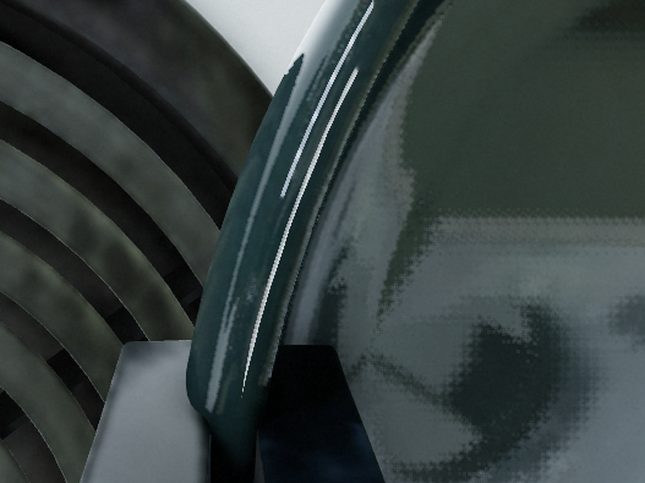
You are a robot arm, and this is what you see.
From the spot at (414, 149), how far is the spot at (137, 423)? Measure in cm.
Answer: 4.0 cm
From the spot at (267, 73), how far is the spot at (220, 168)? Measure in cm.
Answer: 2.0 cm
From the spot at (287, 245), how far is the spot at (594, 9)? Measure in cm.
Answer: 5.4 cm
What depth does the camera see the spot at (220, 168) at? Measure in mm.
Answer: 176 mm
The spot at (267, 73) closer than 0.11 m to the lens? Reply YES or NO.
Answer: NO
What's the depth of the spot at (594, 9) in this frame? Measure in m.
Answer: 0.105 m
